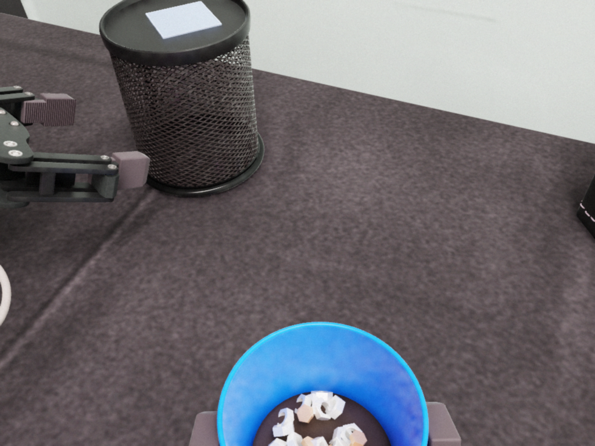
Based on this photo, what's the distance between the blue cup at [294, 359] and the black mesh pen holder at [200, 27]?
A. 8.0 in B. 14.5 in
A

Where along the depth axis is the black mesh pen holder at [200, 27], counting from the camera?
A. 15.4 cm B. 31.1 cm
B

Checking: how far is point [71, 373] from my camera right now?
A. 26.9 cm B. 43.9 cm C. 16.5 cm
A

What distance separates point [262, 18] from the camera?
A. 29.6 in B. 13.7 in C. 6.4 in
A

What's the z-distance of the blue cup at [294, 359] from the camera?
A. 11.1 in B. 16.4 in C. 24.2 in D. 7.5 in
D

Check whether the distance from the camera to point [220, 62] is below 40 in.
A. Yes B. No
A

